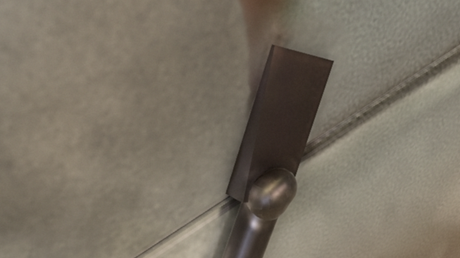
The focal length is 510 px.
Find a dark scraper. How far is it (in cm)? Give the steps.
Pixel: (270, 138)
Edges: (228, 181), (291, 201)
Size in the image = √((291 - 228)² + (201 - 181)²) = 66 px
Physical size ≈ 2.5 cm
Depth = focal length · physical size / size in the image = 510 · 2.5 / 66 = 19.3 cm
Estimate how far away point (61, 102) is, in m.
0.15
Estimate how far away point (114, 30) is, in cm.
15.2
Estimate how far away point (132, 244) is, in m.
0.19
